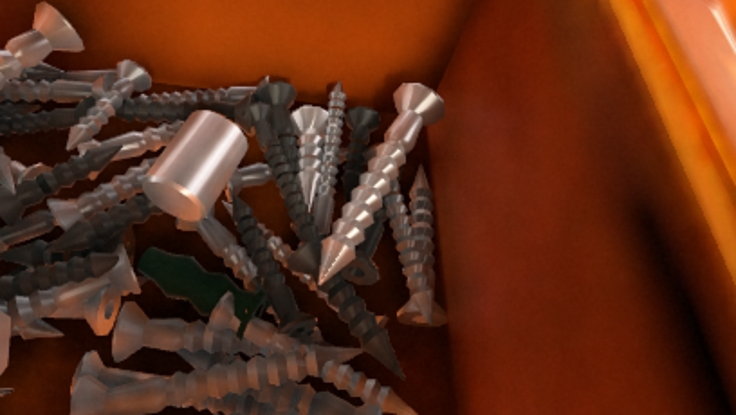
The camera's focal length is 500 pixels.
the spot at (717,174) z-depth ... 1.6in
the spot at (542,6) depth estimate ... 2.4in
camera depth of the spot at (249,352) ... 2.9in
